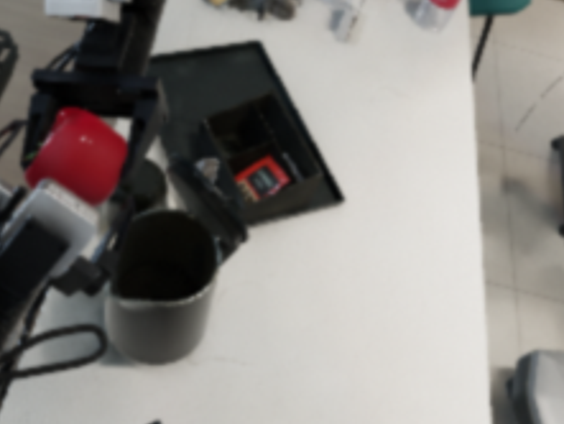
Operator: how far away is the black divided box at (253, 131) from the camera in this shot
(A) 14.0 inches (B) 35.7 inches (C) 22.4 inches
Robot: B
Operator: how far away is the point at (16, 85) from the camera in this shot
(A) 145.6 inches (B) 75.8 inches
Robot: B
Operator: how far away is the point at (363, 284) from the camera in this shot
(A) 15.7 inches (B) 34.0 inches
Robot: B
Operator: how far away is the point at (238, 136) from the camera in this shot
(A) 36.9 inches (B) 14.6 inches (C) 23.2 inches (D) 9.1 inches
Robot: A
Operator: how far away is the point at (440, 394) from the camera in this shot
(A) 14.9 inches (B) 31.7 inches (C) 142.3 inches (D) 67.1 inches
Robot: B
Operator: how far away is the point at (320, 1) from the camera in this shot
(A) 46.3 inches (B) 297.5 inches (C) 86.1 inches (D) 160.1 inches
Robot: A
